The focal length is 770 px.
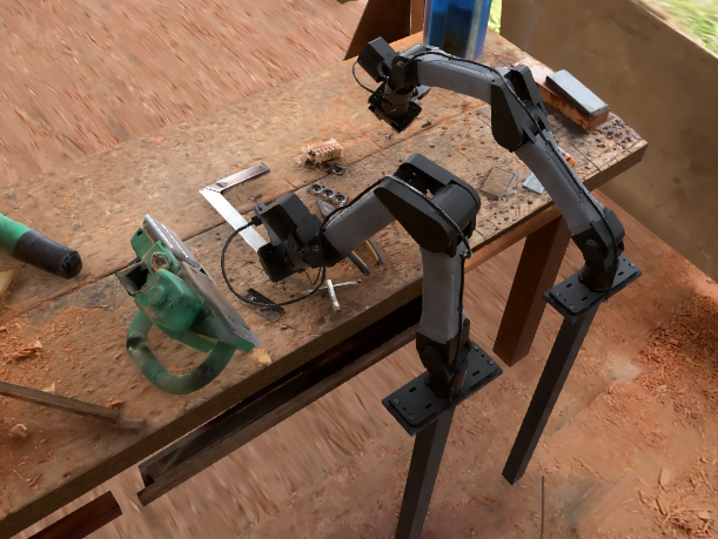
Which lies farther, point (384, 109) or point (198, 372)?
point (384, 109)

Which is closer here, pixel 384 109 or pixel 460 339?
pixel 460 339

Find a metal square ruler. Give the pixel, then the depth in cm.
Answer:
[227,213], 153.9 cm

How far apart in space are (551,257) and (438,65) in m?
0.74

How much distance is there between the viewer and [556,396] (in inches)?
70.18

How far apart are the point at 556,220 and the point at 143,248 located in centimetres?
99.7

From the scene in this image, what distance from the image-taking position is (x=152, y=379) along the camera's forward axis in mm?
1284

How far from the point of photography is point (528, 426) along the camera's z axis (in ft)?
6.20

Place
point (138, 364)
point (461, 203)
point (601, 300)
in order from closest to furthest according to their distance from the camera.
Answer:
point (461, 203), point (138, 364), point (601, 300)

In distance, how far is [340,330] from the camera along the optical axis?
1.43 meters

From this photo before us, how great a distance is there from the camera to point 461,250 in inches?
42.52

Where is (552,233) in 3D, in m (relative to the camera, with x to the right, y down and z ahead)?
(0.486, -0.091, 1.897)

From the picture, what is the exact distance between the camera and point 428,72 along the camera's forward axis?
1.45 metres

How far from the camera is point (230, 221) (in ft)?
5.00

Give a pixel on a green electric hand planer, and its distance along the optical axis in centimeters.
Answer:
(180, 290), 123.4 centimeters

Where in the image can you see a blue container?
(453,9)

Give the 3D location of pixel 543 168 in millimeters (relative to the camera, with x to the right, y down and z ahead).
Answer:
(337, -184, 1382)

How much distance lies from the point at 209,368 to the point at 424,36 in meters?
1.06

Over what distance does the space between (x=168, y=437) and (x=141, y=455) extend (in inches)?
1.92

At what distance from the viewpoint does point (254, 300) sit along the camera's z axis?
1.43m
